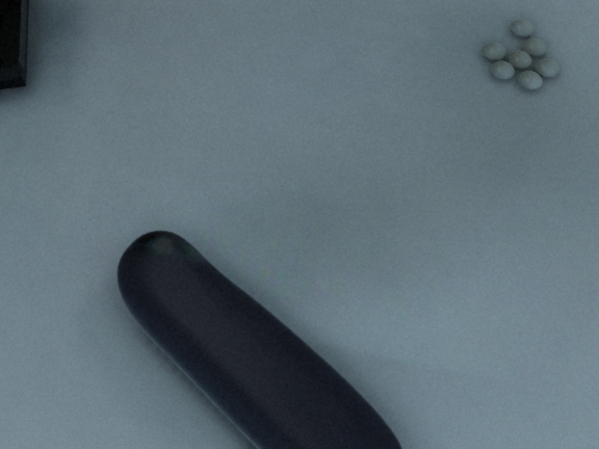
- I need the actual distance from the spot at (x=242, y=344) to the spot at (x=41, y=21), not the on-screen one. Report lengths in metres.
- 0.32 m
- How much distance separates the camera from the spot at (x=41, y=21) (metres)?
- 0.54 m
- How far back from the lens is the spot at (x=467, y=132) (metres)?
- 0.48 m
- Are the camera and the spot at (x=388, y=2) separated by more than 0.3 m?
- yes
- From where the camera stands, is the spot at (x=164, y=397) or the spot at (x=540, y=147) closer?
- the spot at (x=164, y=397)
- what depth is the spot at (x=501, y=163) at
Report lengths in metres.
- 0.46 m
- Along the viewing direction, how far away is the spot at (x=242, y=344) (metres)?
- 0.36 m
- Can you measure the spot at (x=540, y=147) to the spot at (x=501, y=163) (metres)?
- 0.03 m
